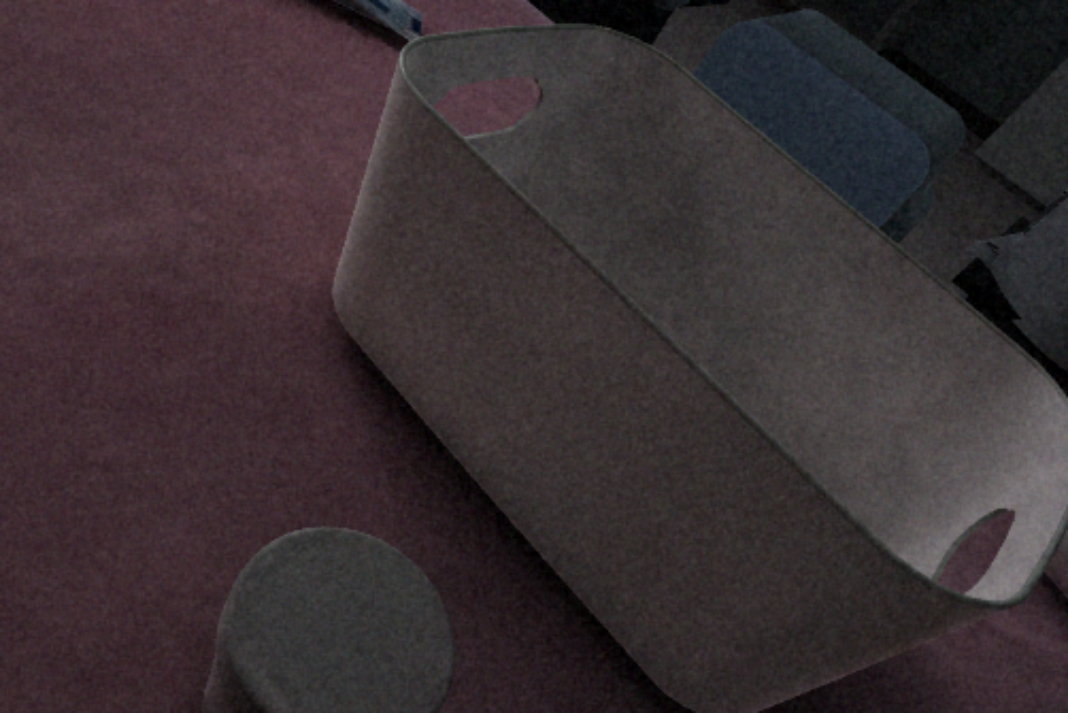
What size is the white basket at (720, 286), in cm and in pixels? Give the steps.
Actual size: about 21.2 cm
Opposite edges: (378, 130), (968, 625)
Size in the image = sqrt((968 - 378)^2 + (625 - 130)^2) = 770 px
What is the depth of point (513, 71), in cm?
34.9
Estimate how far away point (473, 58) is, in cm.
32.4
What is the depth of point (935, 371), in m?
0.341
